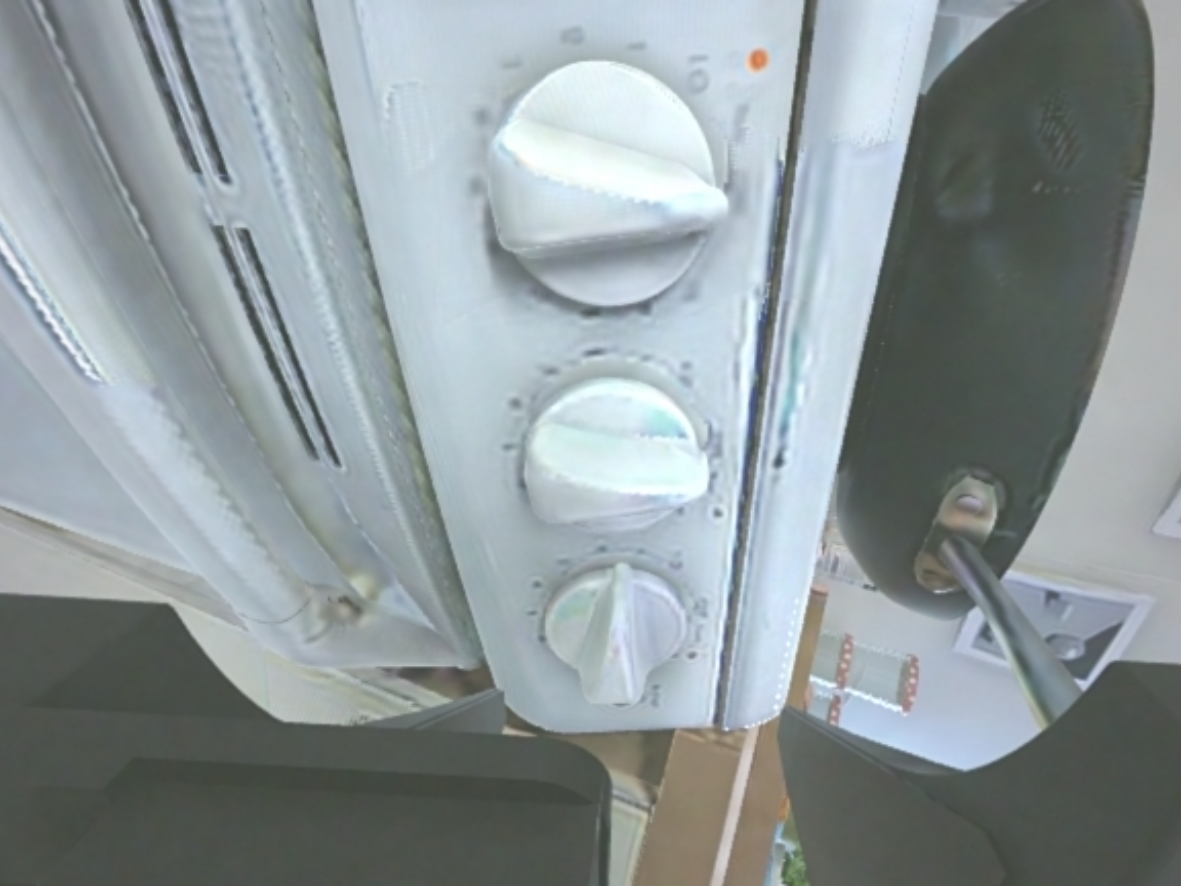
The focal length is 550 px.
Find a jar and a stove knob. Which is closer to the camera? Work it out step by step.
Jar: at (892, 673), depth ~ 82.6 cm
Stove knob: at (597, 236), depth ~ 11.1 cm
Compare the depths: 11.1 < 82.6
Closer to the camera: stove knob
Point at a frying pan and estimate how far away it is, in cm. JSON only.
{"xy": [968, 269], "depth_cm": 17.5}
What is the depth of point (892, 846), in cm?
8.4
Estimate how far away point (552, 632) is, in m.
0.192
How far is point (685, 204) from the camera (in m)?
0.109
